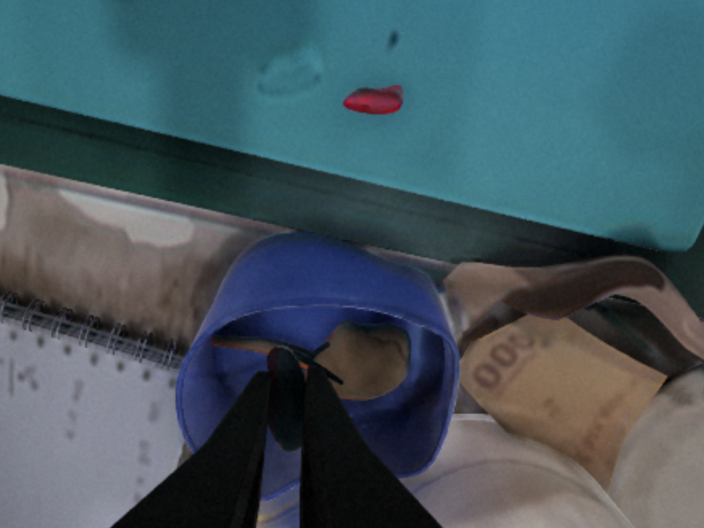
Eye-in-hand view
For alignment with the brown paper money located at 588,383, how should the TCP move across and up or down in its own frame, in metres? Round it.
0.09 m right / 0.03 m down.
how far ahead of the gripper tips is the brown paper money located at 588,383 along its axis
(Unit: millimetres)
Approx. 39 mm.
